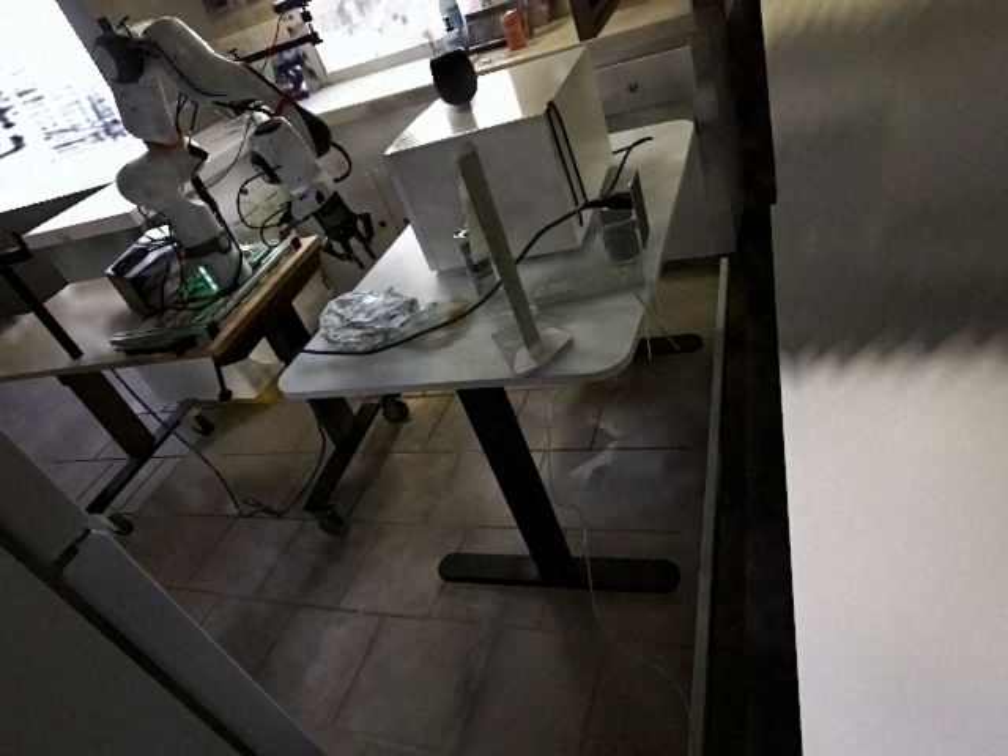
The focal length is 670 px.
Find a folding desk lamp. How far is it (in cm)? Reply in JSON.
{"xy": [550, 342], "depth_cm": 121.2}
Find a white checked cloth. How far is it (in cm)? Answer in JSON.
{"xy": [345, 317], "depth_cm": 159.0}
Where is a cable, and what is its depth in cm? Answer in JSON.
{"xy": [270, 511], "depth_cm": 196.1}
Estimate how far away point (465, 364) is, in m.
1.267
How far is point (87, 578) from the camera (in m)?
0.671
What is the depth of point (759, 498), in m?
1.741
